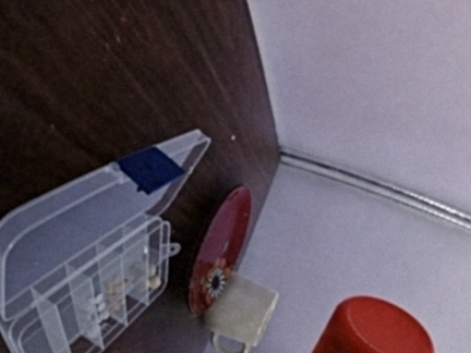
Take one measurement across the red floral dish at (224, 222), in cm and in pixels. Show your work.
Physical span ≈ 15.2 cm
Edges: (190, 314), (243, 183)
Span in the image = √((243 - 190)² + (314 - 183)²) = 141 px
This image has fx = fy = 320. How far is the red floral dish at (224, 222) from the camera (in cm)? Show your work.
Depth = focal length × physical span / span in the image = 320 × 15.2 / 141 = 34.5 cm
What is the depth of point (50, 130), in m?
0.12
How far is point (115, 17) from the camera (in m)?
0.13
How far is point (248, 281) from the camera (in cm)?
45.7
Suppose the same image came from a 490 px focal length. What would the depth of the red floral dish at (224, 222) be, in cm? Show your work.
Depth = focal length × physical span / span in the image = 490 × 15.2 / 141 = 52.8 cm
